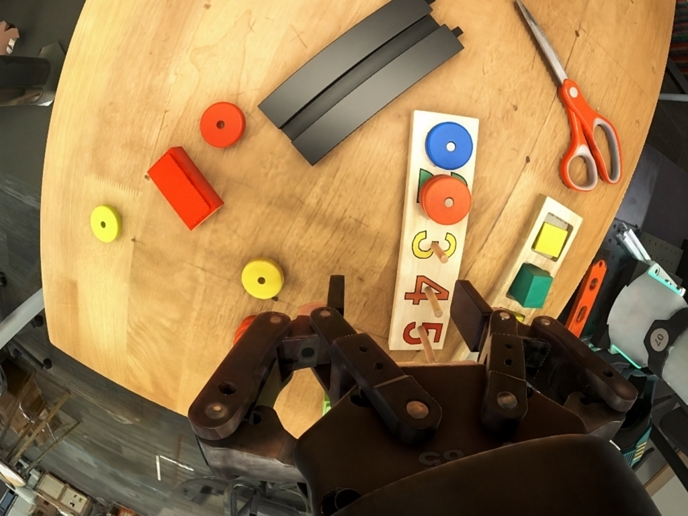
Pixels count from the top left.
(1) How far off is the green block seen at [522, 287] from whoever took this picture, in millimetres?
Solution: 264 mm
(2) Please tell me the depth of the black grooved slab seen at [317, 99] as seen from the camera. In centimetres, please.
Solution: 22.4 cm
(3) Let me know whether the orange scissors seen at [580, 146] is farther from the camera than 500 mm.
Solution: No
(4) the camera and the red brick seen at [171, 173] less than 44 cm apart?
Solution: Yes
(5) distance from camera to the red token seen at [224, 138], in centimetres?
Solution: 22.8 cm
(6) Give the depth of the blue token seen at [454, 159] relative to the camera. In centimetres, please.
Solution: 22.5 cm
